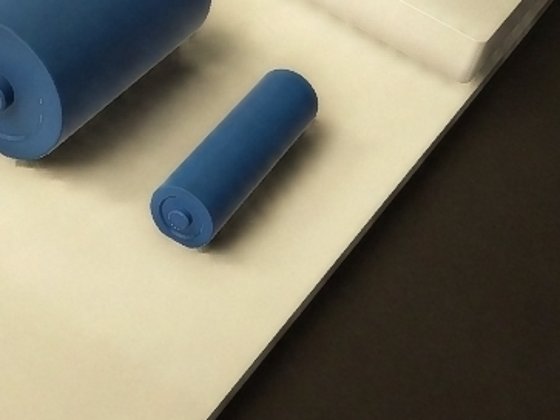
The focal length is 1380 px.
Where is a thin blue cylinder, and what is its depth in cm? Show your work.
Pixel: (219, 179)
Edges: (209, 134), (262, 179)
Span in the image = sqrt((262 - 209)^2 + (179 - 134)^2) = 70 px
Actual span ≈ 1.5 cm
Depth = focal length * actual span / span in the image = 1380 * 1.5 / 70 = 29.6 cm
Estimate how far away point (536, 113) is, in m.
0.353
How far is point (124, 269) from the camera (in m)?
0.274
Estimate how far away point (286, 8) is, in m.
0.351
